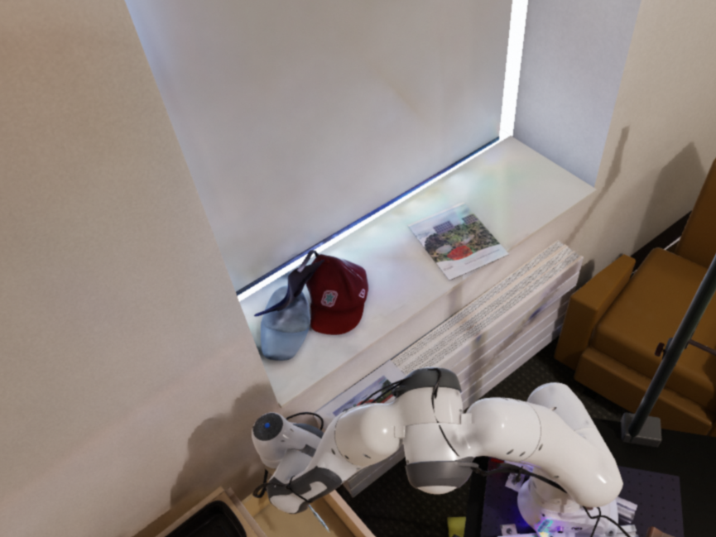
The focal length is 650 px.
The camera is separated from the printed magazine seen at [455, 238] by 7 ft.
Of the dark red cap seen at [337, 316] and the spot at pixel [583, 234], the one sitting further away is the spot at pixel [583, 234].
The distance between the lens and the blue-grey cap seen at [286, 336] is 6 ft.
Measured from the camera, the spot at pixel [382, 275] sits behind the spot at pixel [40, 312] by 3 ft.
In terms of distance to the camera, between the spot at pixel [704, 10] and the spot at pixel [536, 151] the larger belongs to the spot at pixel [536, 151].
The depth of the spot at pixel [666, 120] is 8 ft.
